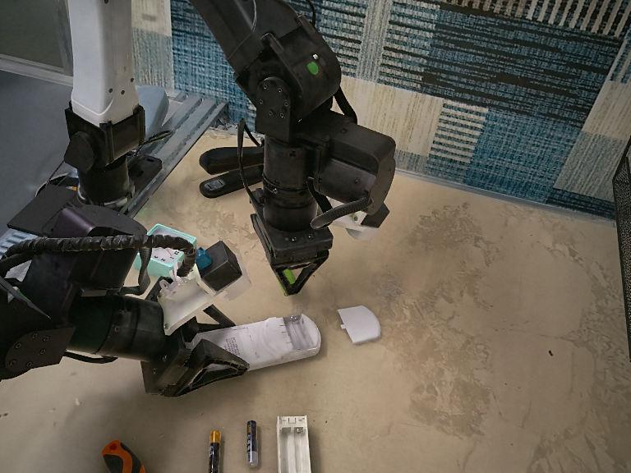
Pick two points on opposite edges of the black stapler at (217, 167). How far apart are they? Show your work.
Real size: about 6.7 cm
Endpoints: (214, 148), (223, 195)
Size in pixels = sqrt((223 - 214)^2 + (195 - 148)^2) = 48 px
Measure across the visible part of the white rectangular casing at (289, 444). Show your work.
Real size: about 3.1 cm
Endpoints: (277, 445), (308, 444)
Size in pixels = sqrt((308 - 277)^2 + (445 - 444)^2) = 31 px
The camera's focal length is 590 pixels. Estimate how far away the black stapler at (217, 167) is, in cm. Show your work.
Depth = focal length * real size / size in pixels = 590 * 6.7 / 48 = 82.4 cm
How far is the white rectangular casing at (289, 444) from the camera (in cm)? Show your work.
Depth = focal length * real size / size in pixels = 590 * 3.1 / 31 = 59.0 cm
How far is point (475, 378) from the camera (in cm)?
64.9
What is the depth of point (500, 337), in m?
0.69
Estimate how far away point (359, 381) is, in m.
0.63
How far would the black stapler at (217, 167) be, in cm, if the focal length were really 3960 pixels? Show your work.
Depth = focal length * real size / size in pixels = 3960 * 6.7 / 48 = 552.8 cm
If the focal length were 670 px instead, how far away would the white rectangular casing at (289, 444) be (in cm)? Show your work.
Depth = focal length * real size / size in pixels = 670 * 3.1 / 31 = 67.0 cm
